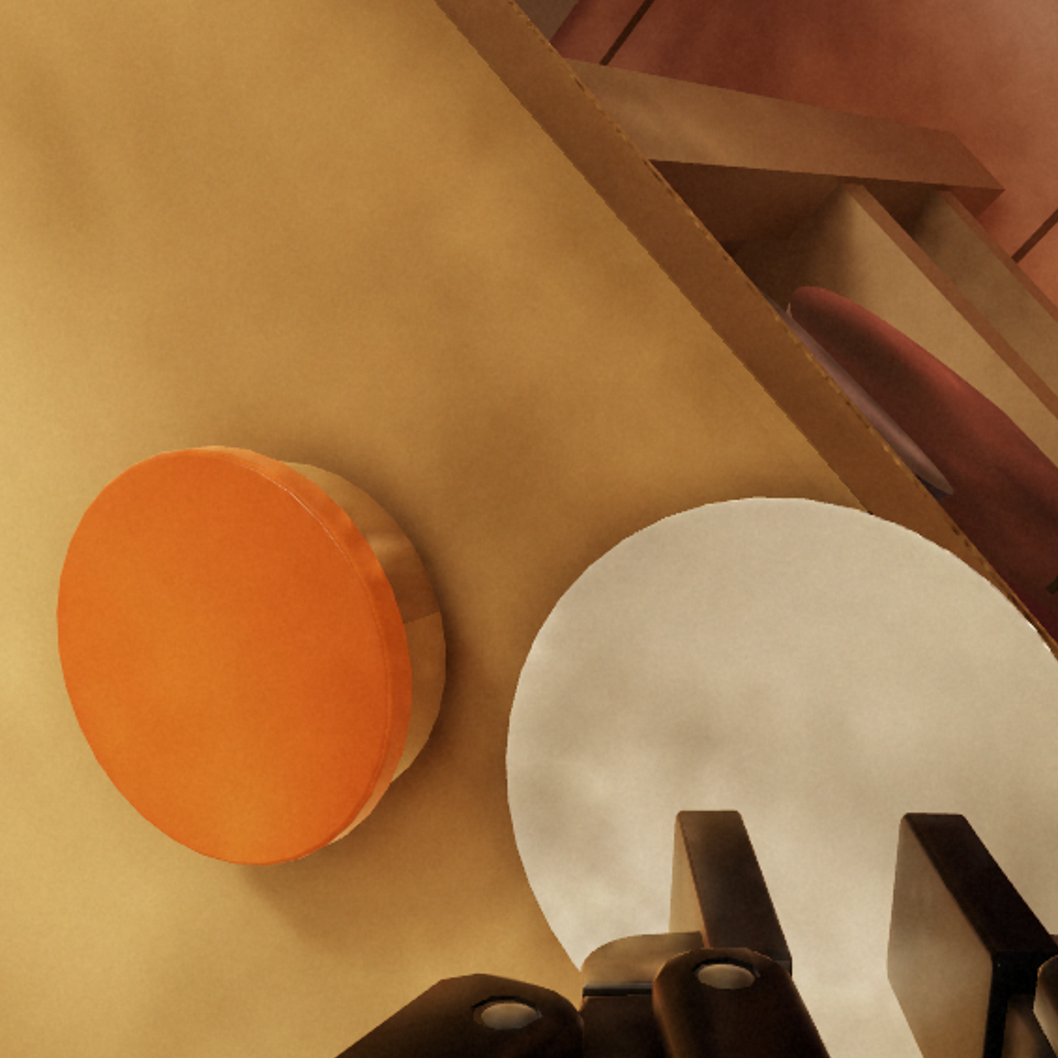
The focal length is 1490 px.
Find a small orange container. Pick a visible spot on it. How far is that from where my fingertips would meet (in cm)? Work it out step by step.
Where the fingertips would meet: pixel (812, 887), depth ≈ 17.0 cm
Small orange container: pixel (264, 669), depth ≈ 26.6 cm
Forward = object depth − fingertip depth = 26.6 − 17.0 = 9.6 cm
Right of the fingertips ≈ -8.5 cm
Down from the fingertips ≈ -2.4 cm
Straight-line distance = √(forward² + right² + down²) = √(9.6² + (-8.5)² + (-2.4)²) = 13.0 cm
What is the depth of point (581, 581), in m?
0.242
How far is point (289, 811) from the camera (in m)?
0.271
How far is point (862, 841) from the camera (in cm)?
24.7
